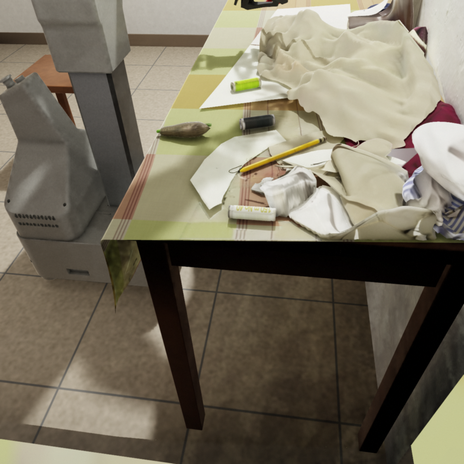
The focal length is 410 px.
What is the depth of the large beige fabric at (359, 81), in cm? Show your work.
Real size ~ 39.2 cm
Endpoints: (257, 69), (439, 91)
Size in pixels = sqrt((439 - 257)**2 + (91 - 69)**2) = 183 px
Depth = focal length * real size / size in pixels = 410 * 39.2 / 183 = 87.8 cm
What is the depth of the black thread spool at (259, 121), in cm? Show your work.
Real size ~ 6.7 cm
Endpoints: (239, 124), (275, 119)
Size in pixels = sqrt((275 - 239)**2 + (124 - 119)**2) = 36 px
Depth = focal length * real size / size in pixels = 410 * 6.7 / 36 = 76.3 cm
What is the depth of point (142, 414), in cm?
112.6
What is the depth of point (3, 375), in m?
1.225
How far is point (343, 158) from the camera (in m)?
0.616
